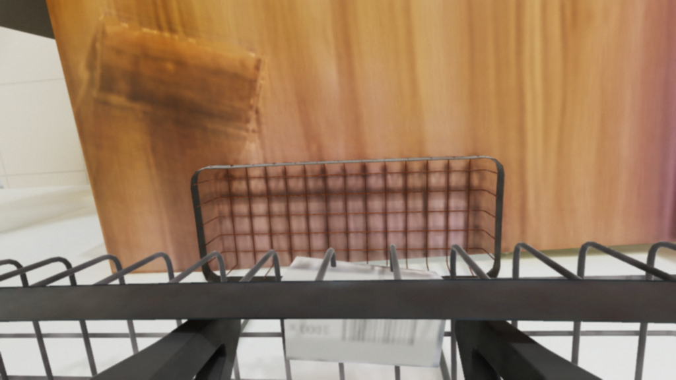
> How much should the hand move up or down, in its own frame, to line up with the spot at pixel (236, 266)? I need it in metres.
down 0.166 m
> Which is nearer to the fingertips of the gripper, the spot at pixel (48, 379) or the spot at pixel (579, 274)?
the spot at pixel (579, 274)
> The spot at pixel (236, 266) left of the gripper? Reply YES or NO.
YES
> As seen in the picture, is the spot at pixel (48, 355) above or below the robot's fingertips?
below
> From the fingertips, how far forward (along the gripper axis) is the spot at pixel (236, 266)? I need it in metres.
about 0.243 m
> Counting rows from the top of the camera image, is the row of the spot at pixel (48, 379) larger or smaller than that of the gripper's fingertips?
larger
